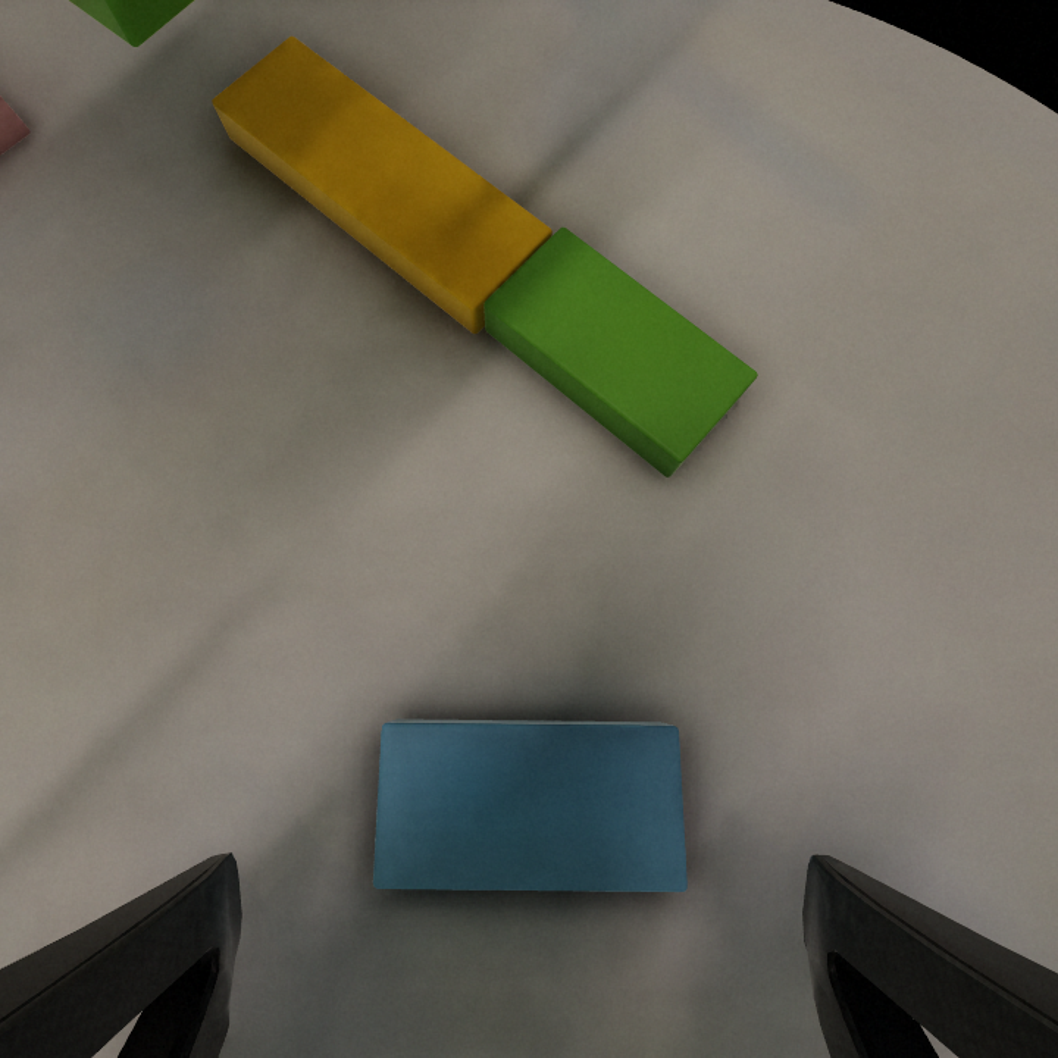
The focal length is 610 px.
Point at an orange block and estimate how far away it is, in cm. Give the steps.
Pixel: (420, 194)
Edge pixels: (338, 226), (413, 126)
Size in pixels = sqrt((413 - 338)**2 + (226 - 126)**2) = 125 px
True size ~ 3.3 cm
Distance = focal length * true size / size in pixels = 610 * 3.3 / 125 = 16.1 cm
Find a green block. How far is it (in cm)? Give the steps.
Pixel: (612, 375)
Edge pixels: (518, 268), (714, 427)
Size in pixels = sqrt((714 - 518)**2 + (427 - 268)**2) = 252 px
True size ~ 6.2 cm
Distance = focal length * true size / size in pixels = 610 * 6.2 / 252 = 15.0 cm
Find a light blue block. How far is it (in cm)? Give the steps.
Pixel: (597, 781)
Edge pixels: (377, 803), (683, 807)
Size in pixels = sqrt((683 - 377)**2 + (807 - 803)**2) = 306 px
True size ~ 6.2 cm
Distance = focal length * true size / size in pixels = 610 * 6.2 / 306 = 12.4 cm
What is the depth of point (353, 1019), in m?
0.13
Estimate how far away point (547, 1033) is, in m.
0.13
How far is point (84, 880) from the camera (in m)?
0.13
